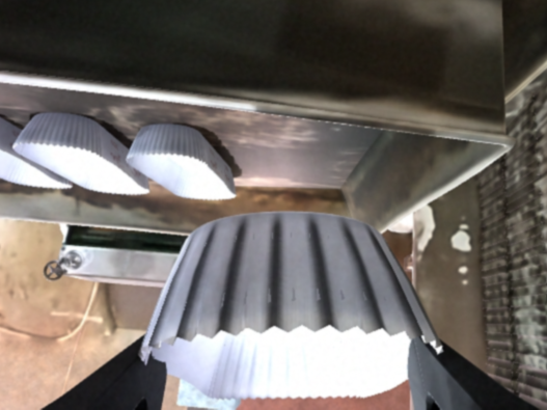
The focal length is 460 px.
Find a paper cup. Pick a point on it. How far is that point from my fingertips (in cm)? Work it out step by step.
Where the fingertips would meet: at (285, 349), depth ~ 11.1 cm
Paper cup: at (349, 300), depth ~ 8.0 cm
Forward = object depth - fingertip depth = 8.0 - 11.1 = -3.1 cm
Right of the fingertips ~ 1.1 cm
Down from the fingertips ~ -2.0 cm
Straight-line distance = sqrt(forward**2 + right**2 + down**2) = sqrt((-3.1)**2 + 1.1**2 + (-2.0)**2) = 3.8 cm
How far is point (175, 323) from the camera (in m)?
0.084
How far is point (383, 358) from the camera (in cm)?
14.0
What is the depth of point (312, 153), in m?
0.401
